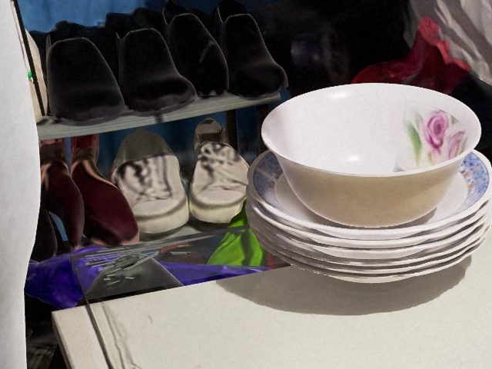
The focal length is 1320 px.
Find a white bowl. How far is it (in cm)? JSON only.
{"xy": [384, 145], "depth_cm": 119.4}
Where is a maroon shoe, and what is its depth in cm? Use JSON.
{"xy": [118, 227], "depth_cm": 184.4}
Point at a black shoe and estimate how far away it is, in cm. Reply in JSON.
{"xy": [165, 85], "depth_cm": 179.5}
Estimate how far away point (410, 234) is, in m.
1.09
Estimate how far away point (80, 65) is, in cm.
183.8
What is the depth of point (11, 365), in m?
0.48
